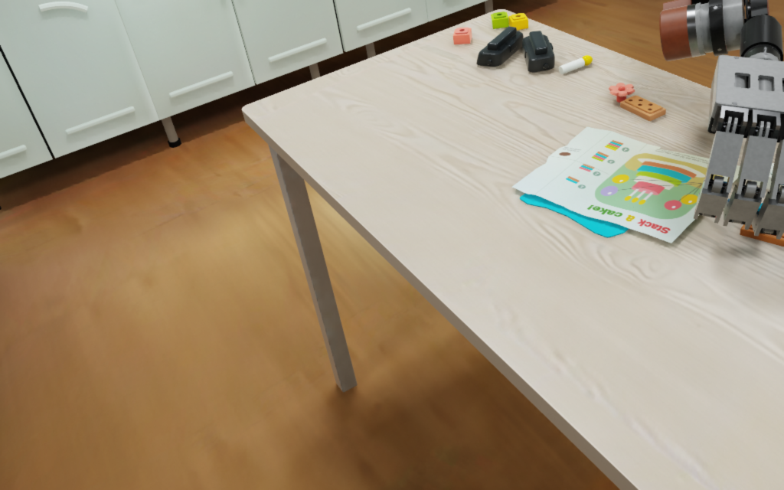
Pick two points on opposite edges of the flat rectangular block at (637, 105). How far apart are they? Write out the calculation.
True size ≈ 6.2 cm
Edges: (625, 99), (660, 116)
Size in the image = √((660 - 625)² + (116 - 99)²) = 39 px
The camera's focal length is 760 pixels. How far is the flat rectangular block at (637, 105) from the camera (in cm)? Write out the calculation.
Distance from the camera = focal length · true size / size in the image = 760 · 6.2 / 39 = 120.8 cm
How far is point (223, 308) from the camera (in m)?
2.106
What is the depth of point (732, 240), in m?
0.890
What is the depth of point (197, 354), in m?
1.972
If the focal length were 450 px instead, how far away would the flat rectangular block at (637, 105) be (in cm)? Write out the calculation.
Distance from the camera = focal length · true size / size in the image = 450 · 6.2 / 39 = 71.5 cm
